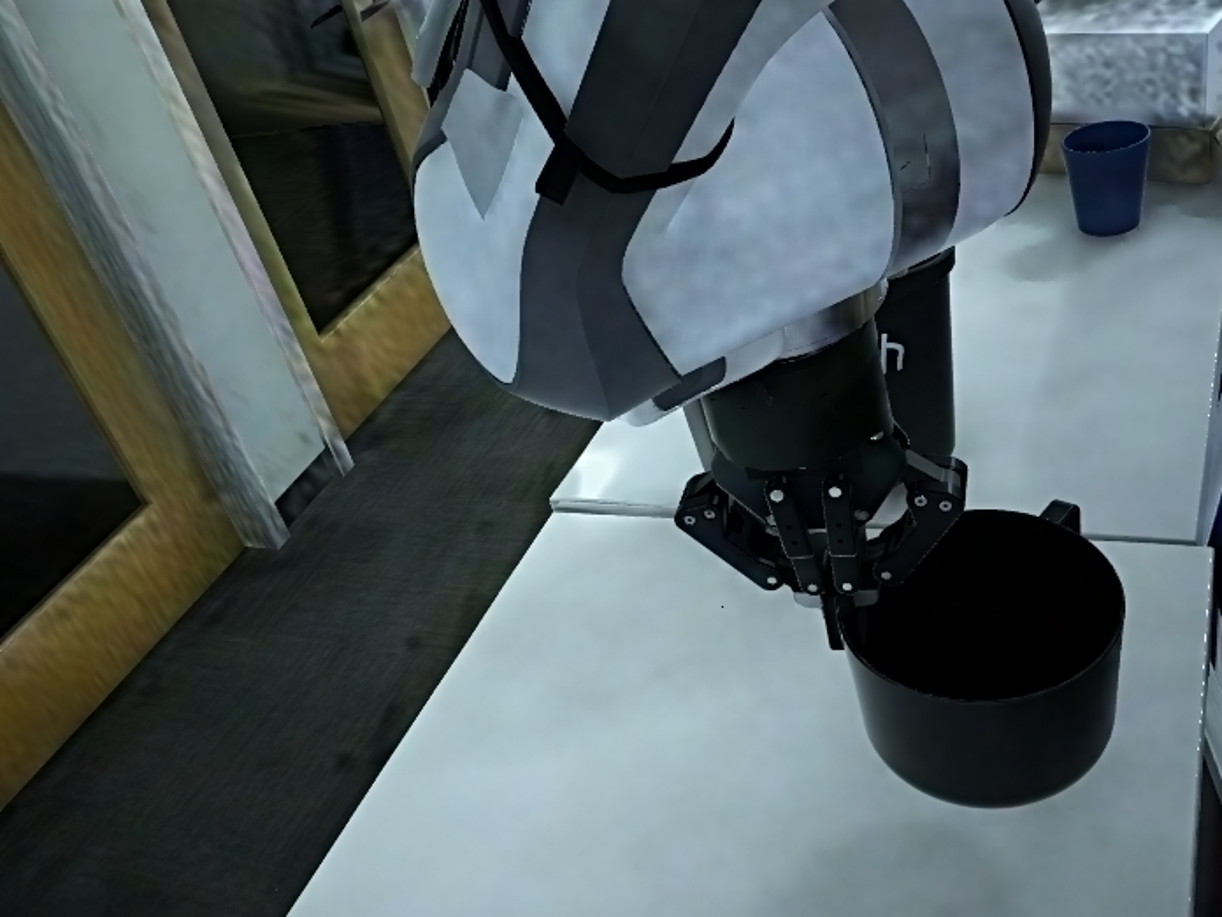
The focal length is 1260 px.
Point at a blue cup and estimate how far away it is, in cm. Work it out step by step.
Pixel: (1096, 192)
Edges: (1105, 121), (1105, 237)
Size in pixels = 237 − 121 = 116 px
True size ≈ 10.0 cm
Depth = focal length × true size ÷ size in pixels = 1260 × 10.0 ÷ 116 = 108.6 cm
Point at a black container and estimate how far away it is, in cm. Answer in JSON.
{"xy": [1020, 654], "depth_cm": 64.9}
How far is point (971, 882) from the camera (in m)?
0.620
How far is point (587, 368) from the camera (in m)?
0.317
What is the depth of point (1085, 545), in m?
0.585
